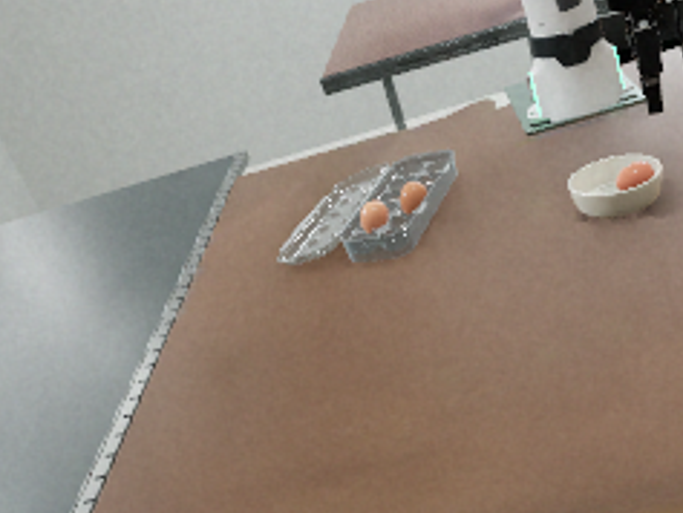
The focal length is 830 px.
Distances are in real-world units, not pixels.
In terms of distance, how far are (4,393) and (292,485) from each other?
57.2cm

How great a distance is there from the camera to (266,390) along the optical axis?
942mm

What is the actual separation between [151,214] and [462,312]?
90.5cm

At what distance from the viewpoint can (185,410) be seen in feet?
3.152

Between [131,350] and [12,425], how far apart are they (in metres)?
0.175

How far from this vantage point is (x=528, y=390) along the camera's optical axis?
30.70 inches

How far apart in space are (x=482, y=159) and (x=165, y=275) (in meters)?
0.549

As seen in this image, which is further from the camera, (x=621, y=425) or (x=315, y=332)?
(x=315, y=332)

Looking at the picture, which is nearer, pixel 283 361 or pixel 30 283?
pixel 283 361

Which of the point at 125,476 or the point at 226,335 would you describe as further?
the point at 226,335

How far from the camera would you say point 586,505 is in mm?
624

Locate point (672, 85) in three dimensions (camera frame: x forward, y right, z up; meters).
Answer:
(1.394, 0.564, 0.289)

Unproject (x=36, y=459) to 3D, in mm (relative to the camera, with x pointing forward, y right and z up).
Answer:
(976, -352, -238)

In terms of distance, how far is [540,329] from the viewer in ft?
2.842

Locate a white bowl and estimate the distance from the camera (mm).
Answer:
[603, 200], 1020 mm

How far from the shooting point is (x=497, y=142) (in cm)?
141.8

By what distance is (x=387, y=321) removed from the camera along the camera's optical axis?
0.992m

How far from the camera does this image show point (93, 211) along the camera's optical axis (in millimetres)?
1835
